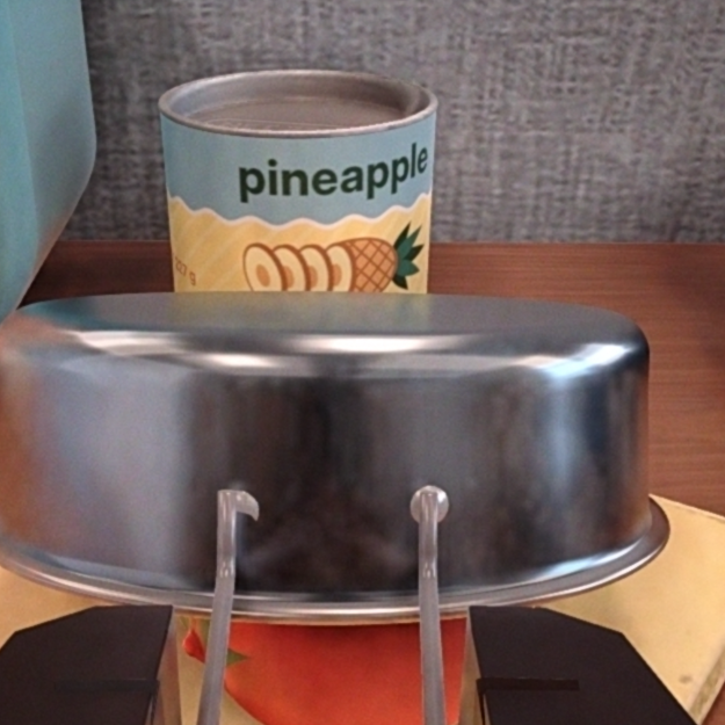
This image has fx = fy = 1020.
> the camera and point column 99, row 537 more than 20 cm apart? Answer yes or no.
No.
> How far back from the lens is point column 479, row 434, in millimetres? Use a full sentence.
From the viewpoint of this photo, point column 479, row 434 is 107 mm away.
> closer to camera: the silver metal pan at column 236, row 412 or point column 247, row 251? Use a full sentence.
Between the silver metal pan at column 236, row 412 and point column 247, row 251, the one that comes first in depth is the silver metal pan at column 236, row 412.
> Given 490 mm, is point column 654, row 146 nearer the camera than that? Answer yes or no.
Yes.
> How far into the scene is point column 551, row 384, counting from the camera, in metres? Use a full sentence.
Relative to the camera, point column 551, row 384 sits at a depth of 0.111 m.
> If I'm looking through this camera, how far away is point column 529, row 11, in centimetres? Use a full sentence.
The z-distance from the camera to point column 529, row 11 is 29.8 cm.
